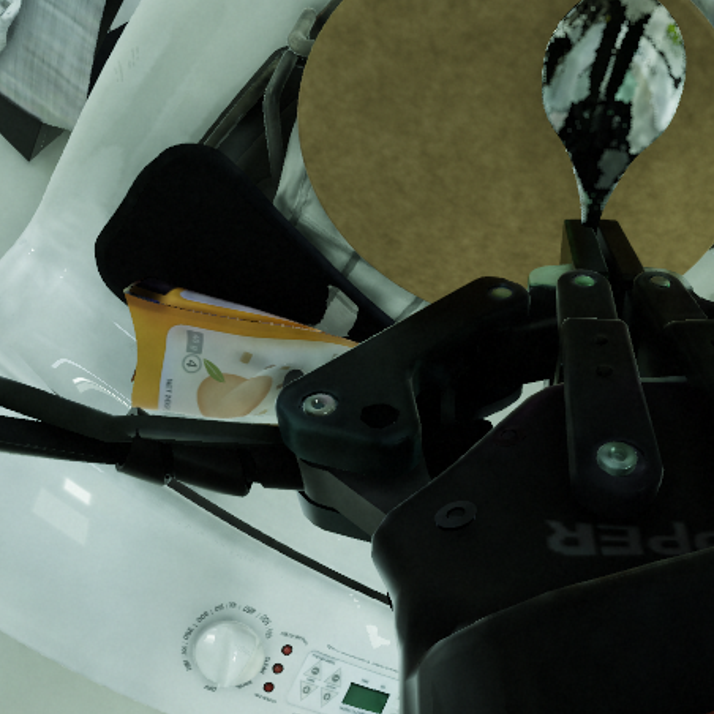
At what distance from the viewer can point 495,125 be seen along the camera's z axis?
0.193 m

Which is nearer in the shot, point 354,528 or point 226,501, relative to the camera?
point 354,528

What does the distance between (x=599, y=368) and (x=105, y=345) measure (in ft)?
1.382

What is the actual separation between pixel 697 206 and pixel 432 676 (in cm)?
20.7

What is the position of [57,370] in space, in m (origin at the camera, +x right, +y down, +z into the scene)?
(-0.230, 0.018, 0.406)

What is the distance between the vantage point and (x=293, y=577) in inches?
16.82

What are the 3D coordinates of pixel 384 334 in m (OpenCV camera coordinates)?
(0.005, -0.004, 0.105)

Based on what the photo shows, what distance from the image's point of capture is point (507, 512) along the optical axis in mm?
71

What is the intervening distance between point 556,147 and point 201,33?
18.7cm

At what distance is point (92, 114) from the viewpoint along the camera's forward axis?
300mm

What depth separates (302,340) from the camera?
0.986 ft

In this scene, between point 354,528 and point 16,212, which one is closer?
point 354,528

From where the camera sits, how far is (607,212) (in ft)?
0.675

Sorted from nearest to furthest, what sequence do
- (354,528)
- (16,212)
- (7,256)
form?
(354,528), (7,256), (16,212)

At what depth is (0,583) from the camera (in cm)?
32.0

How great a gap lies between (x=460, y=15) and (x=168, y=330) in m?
0.208

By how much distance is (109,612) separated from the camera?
355 millimetres
